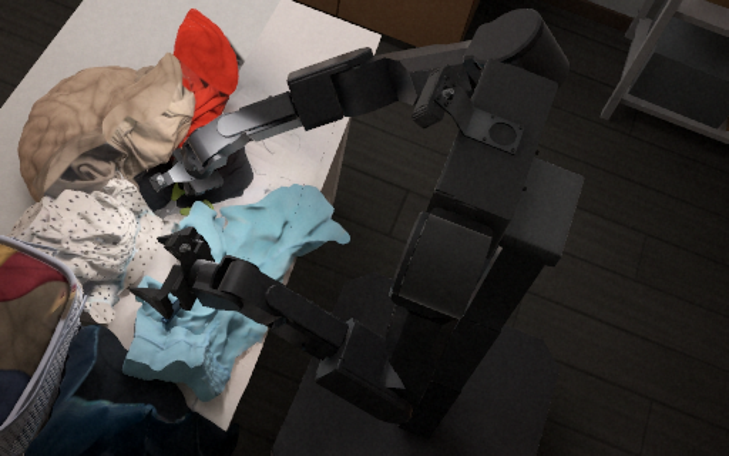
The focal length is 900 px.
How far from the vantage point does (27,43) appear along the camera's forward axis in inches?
114.75

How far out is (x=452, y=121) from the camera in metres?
2.986

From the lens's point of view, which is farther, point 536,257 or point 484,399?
point 484,399

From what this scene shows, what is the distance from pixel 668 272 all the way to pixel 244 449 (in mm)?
1418

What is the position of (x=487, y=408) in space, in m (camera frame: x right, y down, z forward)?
(0.310, 0.453, 2.252)

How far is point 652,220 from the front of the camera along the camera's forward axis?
2.900 m

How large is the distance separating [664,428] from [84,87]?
182.0 centimetres

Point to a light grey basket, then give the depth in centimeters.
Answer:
(17,431), 146.4 centimeters

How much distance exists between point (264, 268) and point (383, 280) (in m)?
0.650

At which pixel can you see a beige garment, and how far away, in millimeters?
[74,126], 1728 millimeters

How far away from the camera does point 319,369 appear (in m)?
1.483

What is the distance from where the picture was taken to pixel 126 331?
171.0 cm

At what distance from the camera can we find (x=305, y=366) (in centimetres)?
250.3

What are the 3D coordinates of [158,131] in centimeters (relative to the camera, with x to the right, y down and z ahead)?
(-40.4, -18.9, 175.8)

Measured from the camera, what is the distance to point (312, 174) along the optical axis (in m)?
1.937

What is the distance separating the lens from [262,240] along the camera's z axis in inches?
71.91

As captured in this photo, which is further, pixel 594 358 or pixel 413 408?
pixel 594 358

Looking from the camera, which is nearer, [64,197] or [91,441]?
[91,441]

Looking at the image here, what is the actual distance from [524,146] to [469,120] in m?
0.086
